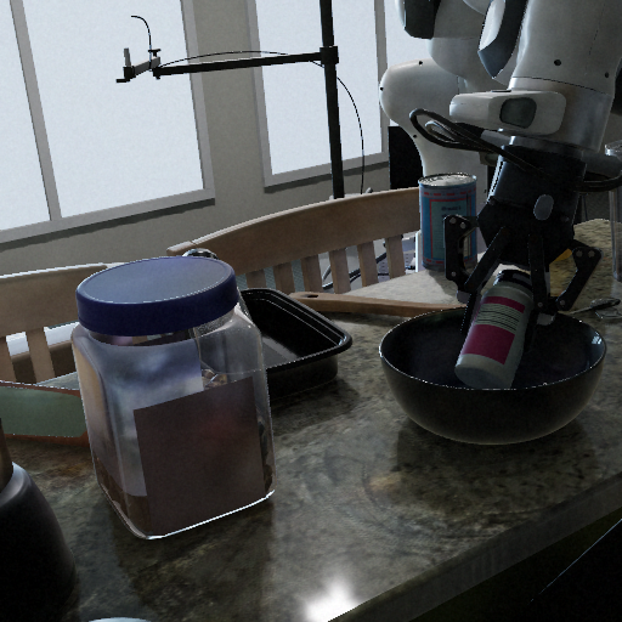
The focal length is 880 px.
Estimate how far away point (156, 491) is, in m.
0.61
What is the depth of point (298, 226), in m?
1.20
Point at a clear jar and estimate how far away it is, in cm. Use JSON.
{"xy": [152, 437], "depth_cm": 59.4}
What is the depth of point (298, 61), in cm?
199.9
